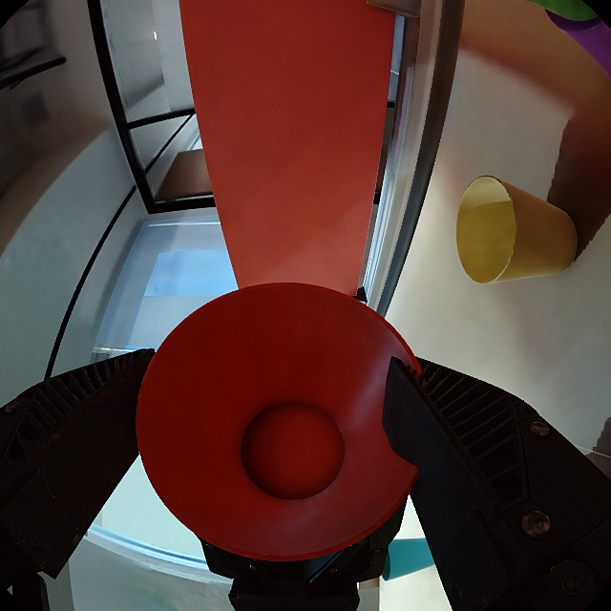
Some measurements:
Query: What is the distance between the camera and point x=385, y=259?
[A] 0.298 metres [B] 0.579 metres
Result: B
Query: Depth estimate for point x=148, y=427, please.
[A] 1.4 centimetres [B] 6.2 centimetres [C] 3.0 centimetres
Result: B
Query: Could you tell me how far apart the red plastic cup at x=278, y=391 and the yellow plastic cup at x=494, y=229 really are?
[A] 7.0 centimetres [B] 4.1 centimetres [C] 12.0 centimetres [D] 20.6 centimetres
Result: D
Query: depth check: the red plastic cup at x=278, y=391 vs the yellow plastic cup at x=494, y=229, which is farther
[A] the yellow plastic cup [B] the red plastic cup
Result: A
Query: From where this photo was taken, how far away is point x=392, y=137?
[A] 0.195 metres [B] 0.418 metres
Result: B
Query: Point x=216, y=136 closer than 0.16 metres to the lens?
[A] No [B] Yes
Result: A
